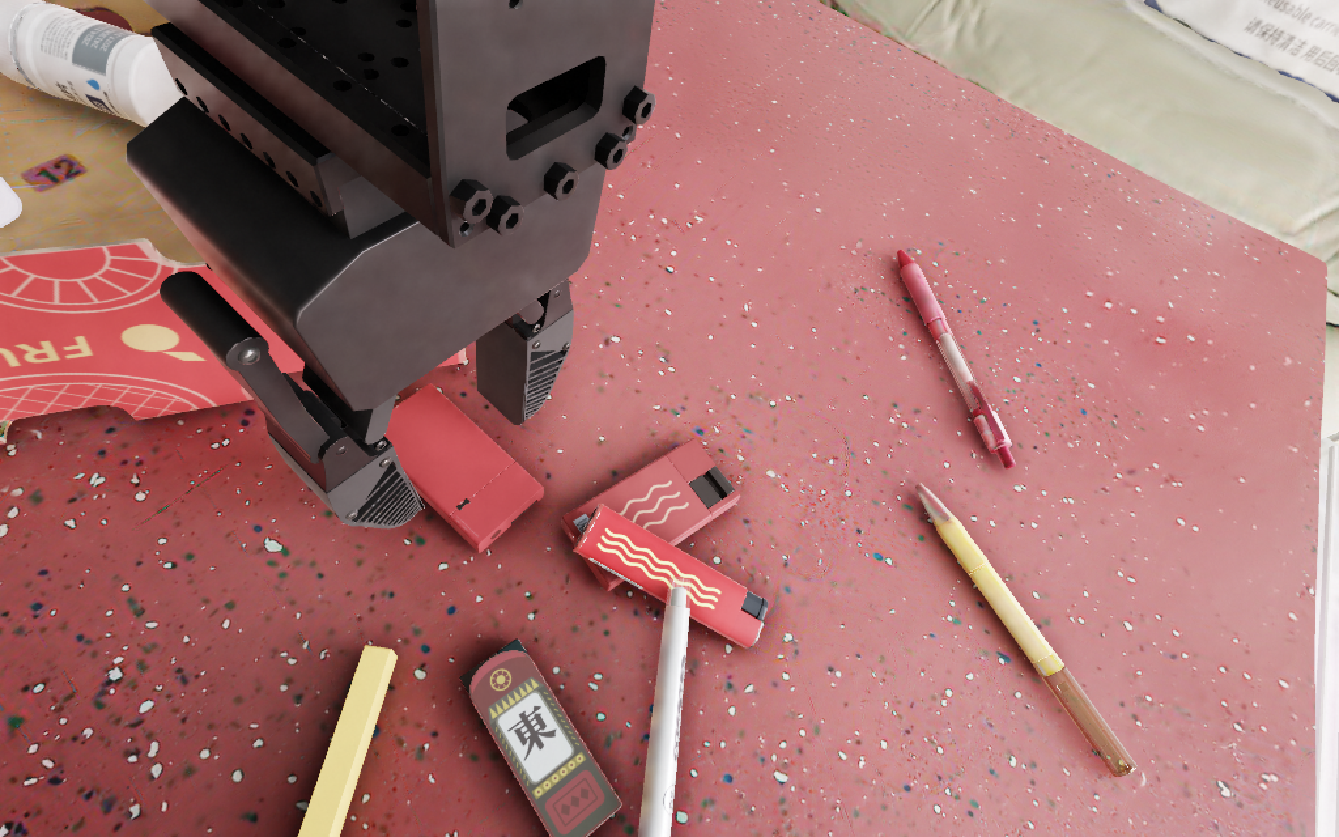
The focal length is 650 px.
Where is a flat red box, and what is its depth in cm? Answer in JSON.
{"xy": [436, 440], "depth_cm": 26.6}
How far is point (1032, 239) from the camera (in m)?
0.426
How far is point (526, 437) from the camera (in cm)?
28.6
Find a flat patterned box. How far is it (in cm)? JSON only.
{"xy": [561, 753], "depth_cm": 21.8}
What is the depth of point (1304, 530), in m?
0.343
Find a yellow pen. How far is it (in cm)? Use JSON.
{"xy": [1011, 610], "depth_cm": 28.0}
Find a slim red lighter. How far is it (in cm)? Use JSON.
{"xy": [612, 553], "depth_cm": 24.5}
